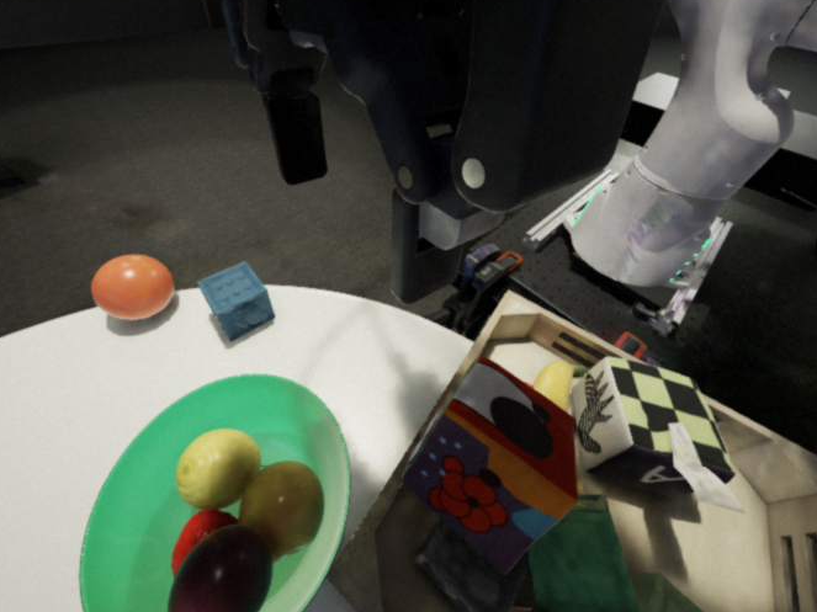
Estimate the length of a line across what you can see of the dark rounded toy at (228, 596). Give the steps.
True size ≈ 4.9 cm
Edges: (178, 571), (258, 611)
Size in the image = sqrt((258 - 178)^2 + (611 - 571)^2) = 89 px
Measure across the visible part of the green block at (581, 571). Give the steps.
True size ≈ 5.7 cm
Edges: (533, 586), (624, 559)
Size in the image = sqrt((624 - 533)^2 + (586 - 559)^2) = 95 px
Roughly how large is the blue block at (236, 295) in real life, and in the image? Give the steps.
True size ≈ 7.5 cm
Edges: (223, 270), (254, 328)
Size in the image = sqrt((254 - 223)^2 + (328 - 270)^2) = 66 px
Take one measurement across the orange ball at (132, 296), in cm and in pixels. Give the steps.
True size ≈ 6.9 cm
Edges: (132, 255), (132, 319)
Size in the image = 319 - 255 = 64 px
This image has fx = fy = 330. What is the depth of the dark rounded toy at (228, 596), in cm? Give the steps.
Distance from the camera = focal length * true size / size in the image = 330 * 4.9 / 89 = 18.2 cm
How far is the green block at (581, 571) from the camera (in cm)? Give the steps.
Distance from the camera = focal length * true size / size in the image = 330 * 5.7 / 95 = 19.8 cm
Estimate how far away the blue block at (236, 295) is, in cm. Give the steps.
Distance from the camera = focal length * true size / size in the image = 330 * 7.5 / 66 = 37.5 cm
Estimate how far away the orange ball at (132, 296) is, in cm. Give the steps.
Distance from the camera = focal length * true size / size in the image = 330 * 6.9 / 64 = 35.6 cm
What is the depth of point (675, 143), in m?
0.372
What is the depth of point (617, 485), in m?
0.294
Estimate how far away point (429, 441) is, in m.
0.205
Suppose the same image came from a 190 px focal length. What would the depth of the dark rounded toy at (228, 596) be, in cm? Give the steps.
Distance from the camera = focal length * true size / size in the image = 190 * 4.9 / 89 = 10.5 cm
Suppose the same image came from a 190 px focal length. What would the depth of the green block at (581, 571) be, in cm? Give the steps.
Distance from the camera = focal length * true size / size in the image = 190 * 5.7 / 95 = 11.4 cm
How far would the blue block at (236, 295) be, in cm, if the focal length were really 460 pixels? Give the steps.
Distance from the camera = focal length * true size / size in the image = 460 * 7.5 / 66 = 52.3 cm
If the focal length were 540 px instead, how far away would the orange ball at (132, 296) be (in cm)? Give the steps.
Distance from the camera = focal length * true size / size in the image = 540 * 6.9 / 64 = 58.2 cm
